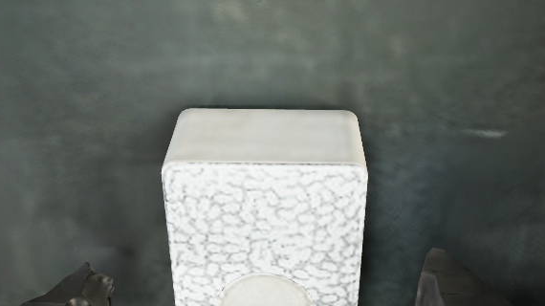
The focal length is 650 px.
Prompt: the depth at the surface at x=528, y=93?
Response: 5.1 inches

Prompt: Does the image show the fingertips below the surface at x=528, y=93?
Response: Yes

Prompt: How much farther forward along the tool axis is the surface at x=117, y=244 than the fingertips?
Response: 0.4 inches

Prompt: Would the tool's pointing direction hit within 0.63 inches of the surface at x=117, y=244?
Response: No

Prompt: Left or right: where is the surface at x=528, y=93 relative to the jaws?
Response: Right

